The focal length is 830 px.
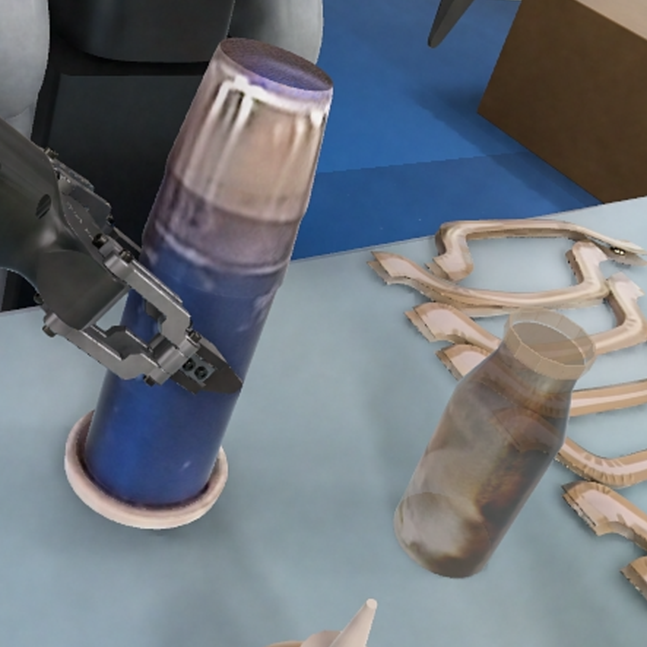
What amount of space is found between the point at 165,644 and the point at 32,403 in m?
0.173

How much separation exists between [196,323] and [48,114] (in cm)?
26.4

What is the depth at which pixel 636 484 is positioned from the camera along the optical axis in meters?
0.587

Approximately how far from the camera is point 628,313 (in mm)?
759

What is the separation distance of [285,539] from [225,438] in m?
0.080

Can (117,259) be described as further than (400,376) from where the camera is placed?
No

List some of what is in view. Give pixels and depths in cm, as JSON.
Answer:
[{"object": "translucent bottle", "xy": [516, 449], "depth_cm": 41.3}, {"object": "handle", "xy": [627, 310], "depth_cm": 76.3}]

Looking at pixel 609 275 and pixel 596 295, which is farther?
pixel 609 275

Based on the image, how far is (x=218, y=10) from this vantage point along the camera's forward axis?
569mm

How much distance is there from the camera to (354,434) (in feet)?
1.805

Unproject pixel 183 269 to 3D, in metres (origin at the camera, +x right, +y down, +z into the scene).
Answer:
(-0.060, -0.023, 0.354)

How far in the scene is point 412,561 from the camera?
18.91 inches

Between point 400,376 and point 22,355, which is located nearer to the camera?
point 22,355

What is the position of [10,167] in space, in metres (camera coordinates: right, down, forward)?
(-0.105, -0.053, 0.281)

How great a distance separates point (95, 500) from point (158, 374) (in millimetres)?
122

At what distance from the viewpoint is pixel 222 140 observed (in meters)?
0.328

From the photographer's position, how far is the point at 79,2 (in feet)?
1.737

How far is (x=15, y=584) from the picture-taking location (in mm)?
406
